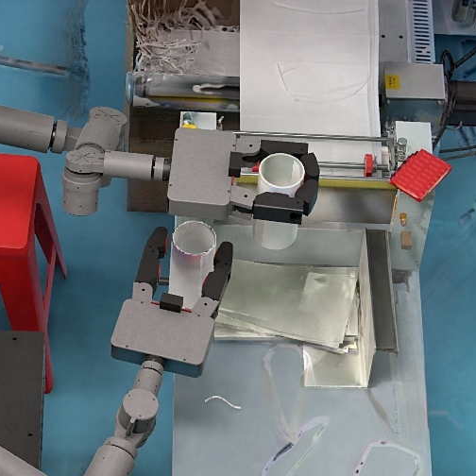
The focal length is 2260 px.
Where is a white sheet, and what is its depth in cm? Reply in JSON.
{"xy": [251, 285], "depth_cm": 454.1}
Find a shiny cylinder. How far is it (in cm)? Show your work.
Pixel: (184, 88)
Opposite edges: (182, 109), (183, 73)
Size in pixels = √((183 − 182)² + (109 − 73)²) = 36 px
Real size ≈ 7.8 cm
Depth = focal length × real size ÷ size in pixels = 2260 × 7.8 ÷ 36 = 489.7 cm
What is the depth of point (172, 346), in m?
4.169
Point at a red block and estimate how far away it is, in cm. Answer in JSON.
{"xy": [418, 170], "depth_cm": 444.3}
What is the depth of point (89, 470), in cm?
394.1
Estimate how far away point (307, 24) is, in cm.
478.0
